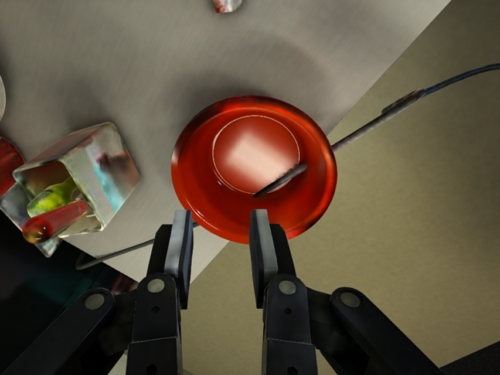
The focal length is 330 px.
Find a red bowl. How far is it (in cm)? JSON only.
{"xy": [225, 146], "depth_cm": 35.6}
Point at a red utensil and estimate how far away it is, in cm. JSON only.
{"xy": [37, 233], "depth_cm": 22.2}
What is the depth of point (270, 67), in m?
0.319
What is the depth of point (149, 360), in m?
0.081
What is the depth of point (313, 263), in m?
1.632
